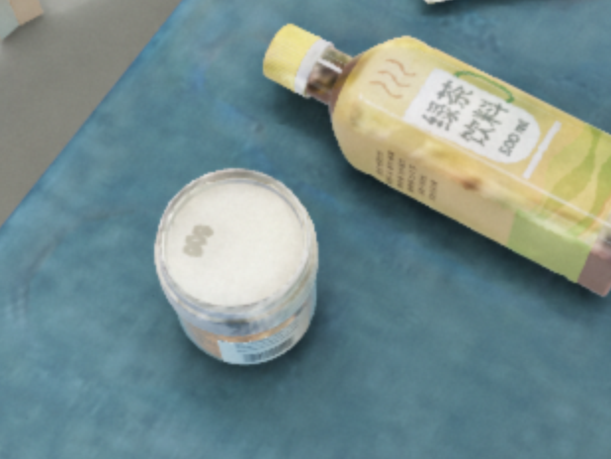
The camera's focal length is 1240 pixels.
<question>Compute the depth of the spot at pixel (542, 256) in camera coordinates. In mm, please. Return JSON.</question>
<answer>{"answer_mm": 596}</answer>
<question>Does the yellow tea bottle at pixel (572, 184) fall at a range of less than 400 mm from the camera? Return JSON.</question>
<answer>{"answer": false}</answer>
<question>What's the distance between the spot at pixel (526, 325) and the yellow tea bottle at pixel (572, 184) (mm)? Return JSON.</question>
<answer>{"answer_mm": 78}</answer>
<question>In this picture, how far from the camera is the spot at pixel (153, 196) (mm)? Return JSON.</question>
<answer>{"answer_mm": 640}</answer>
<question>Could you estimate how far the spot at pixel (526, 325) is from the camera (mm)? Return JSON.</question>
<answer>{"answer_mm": 605}</answer>
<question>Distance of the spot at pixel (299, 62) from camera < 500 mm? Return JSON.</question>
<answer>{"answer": false}</answer>
